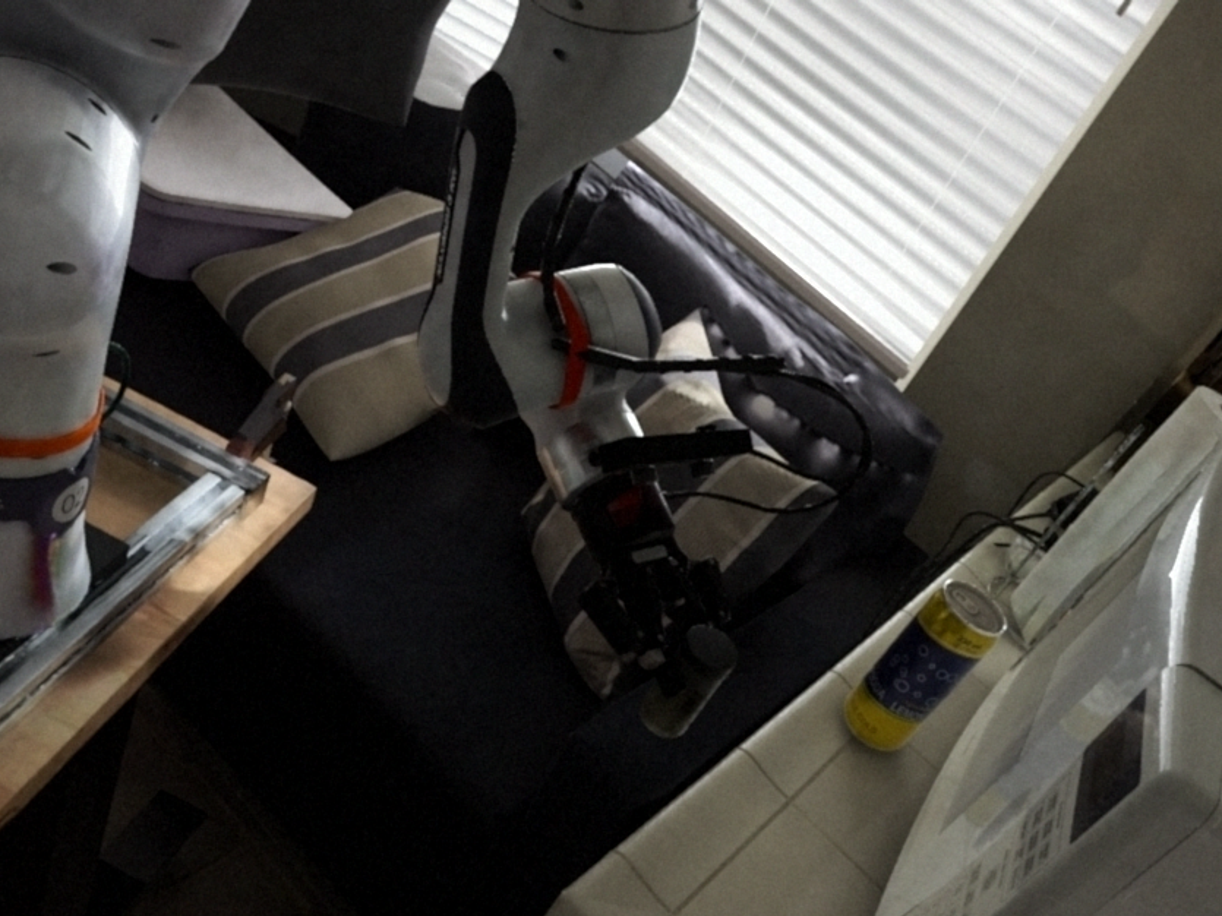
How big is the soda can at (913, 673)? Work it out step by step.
Real size ≈ 15.4 cm
Edge pixels: (856, 737), (987, 594)
Size in the image = √((987 - 856)² + (737 - 594)²) = 194 px
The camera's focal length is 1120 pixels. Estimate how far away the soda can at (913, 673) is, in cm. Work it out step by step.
Depth = focal length · real size / size in the image = 1120 · 15.4 / 194 = 88.9 cm
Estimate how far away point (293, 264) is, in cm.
162.6
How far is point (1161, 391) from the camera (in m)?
1.692
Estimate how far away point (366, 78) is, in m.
1.695
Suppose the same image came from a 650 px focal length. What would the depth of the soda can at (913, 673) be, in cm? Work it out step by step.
Depth = focal length · real size / size in the image = 650 · 15.4 / 194 = 51.6 cm
